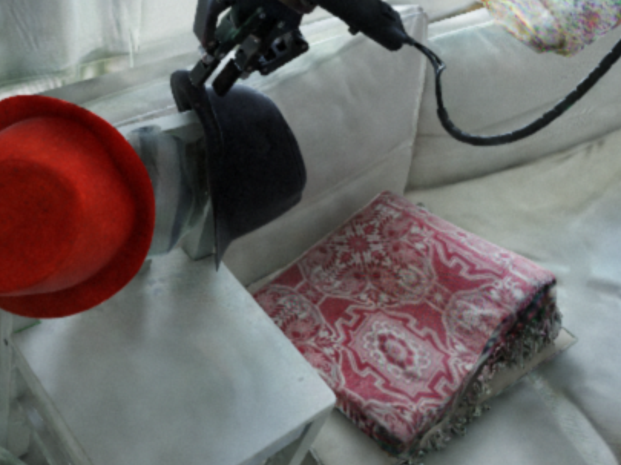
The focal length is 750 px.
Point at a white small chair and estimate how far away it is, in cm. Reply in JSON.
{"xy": [143, 438], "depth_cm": 78.4}
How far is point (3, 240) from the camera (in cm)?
68.1
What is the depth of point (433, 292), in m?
1.186
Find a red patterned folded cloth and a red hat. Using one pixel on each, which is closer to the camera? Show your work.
Red patterned folded cloth: at (442, 295), depth ≈ 118.0 cm
Red hat: at (42, 186), depth ≈ 66.5 cm
Compare the depths: 66.5 < 118.0
Answer: red hat
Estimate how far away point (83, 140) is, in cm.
70.2
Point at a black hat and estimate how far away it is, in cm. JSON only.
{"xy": [252, 184], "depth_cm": 84.0}
